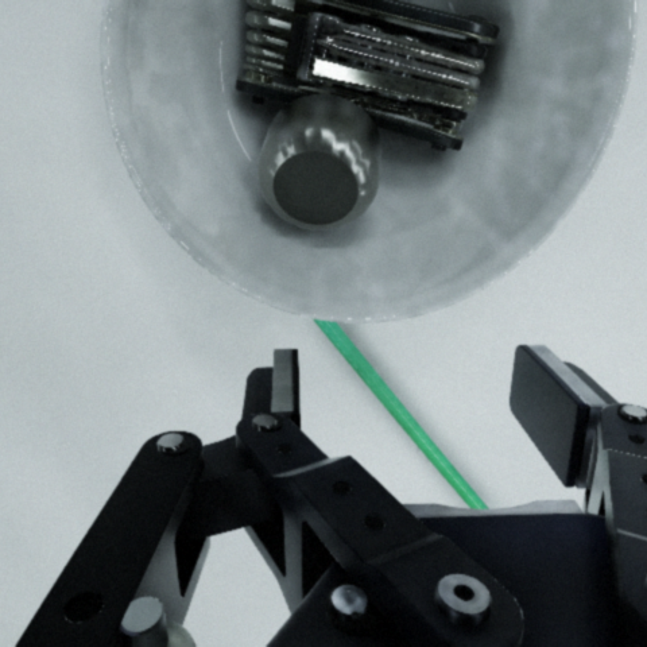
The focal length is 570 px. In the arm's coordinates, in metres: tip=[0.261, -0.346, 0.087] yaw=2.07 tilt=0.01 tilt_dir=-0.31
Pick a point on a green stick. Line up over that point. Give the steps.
Green stick: pixel (347, 345)
Going straight down, the gripper lands at: (359, 272)
Error right in the picture ≈ -0.006 m
Error up in the picture ≈ -0.033 m
Picture right, in the arm's axes = (cos(yaw), sin(yaw)) = (cos(2.07), sin(2.07)) = (-0.479, 0.878)
Picture up, in the arm's axes = (-sin(yaw), cos(yaw)) = (-0.878, -0.479)
Move = error right · picture right + error up · picture up = -0.006 · (-0.479, 0.878) + (-0.033) · (-0.878, -0.479) = (0.032, 0.011) m
New position = tip + move = (0.261, -0.346) + (0.032, 0.011) = (0.293, -0.335) m
Length of the move = √(0.032² + 0.011²) = 0.034 m
Lined up already (within 0.02 m)? 0.034 ≥ 0.02, so no
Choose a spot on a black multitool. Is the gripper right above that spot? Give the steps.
Black multitool: pixel (374, 58)
Going straight down, the gripper lands at: (359, 272)
Error right in the picture ≈ -0.003 m
Error up in the picture ≈ 0.089 m
Picture right, in the arm's axes = (cos(yaw), sin(yaw)) = (cos(2.07), sin(2.07)) = (-0.479, 0.878)
Picture up, in the arm's axes = (-sin(yaw), cos(yaw)) = (-0.878, -0.479)
Move = error right · picture right + error up · picture up = -0.003 · (-0.479, 0.878) + 0.089 · (-0.878, -0.479) = (-0.077, -0.045) m
New position = tip + move = (0.261, -0.346) + (-0.077, -0.045) = (0.184, -0.391) m
Length of the move = √((-0.077)² + (-0.045)²) = 0.089 m
Lined up (within 0.02 m)? 0.089 ≥ 0.02, so no
